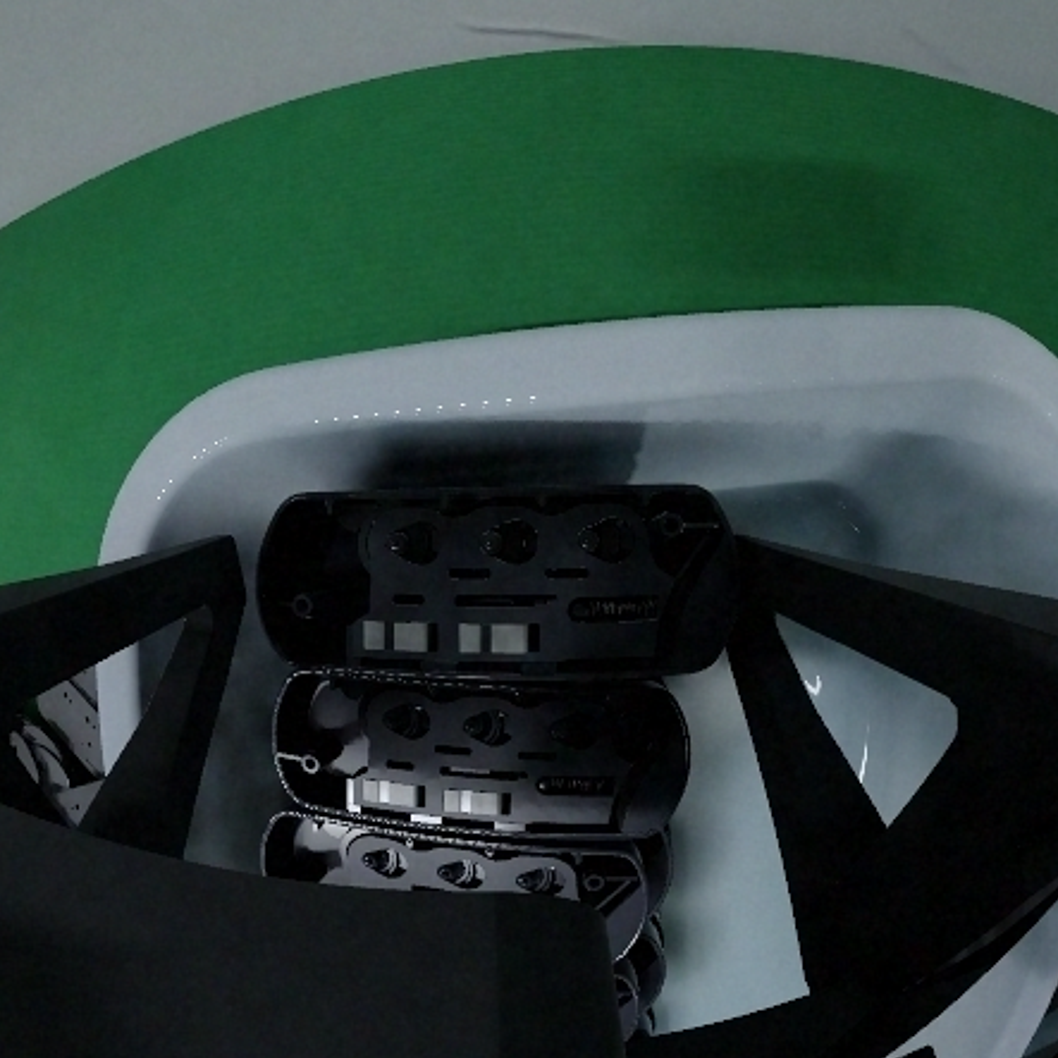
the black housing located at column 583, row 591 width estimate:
3.2 centimeters
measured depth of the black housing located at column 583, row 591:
9.2 centimeters
